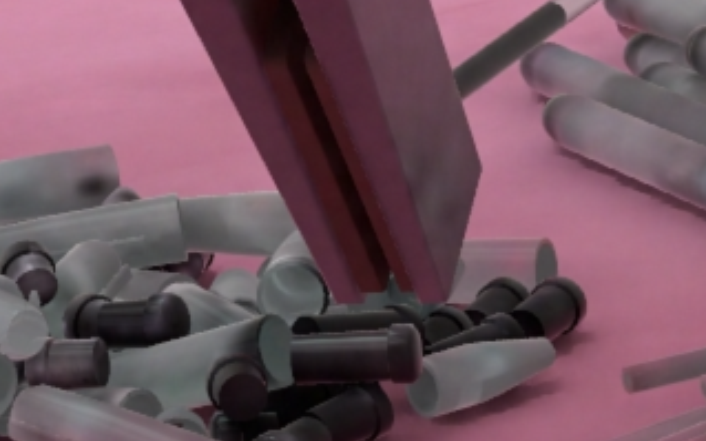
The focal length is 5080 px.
Verify: pixel (131,236) has smaller depth from the camera than pixel (162,147).
A. No
B. Yes
-> B.
Not the pixel distance, the real one: how far is the loose pen cap at (127,437) from pixel (558,21)?
A. 5 cm
B. 8 cm
-> B.
Checking: how far is the loose pen cap at (127,437) from my camera right now?
A. 70 cm
B. 107 cm
C. 164 cm
-> A.
Say the depth of the loose pen plug at (366,419).
A. 34 cm
B. 72 cm
-> B.
Where along the depth axis is pixel (118,45), counting from the camera?
A. 50 cm
B. 102 cm
-> B.
Is pixel (558,21) farther from the camera than pixel (231,275)?
A. No
B. Yes
-> A.
Distance, the loose pen plug at (366,419) to pixel (171,329)? No need to be exact.
-> 4 cm
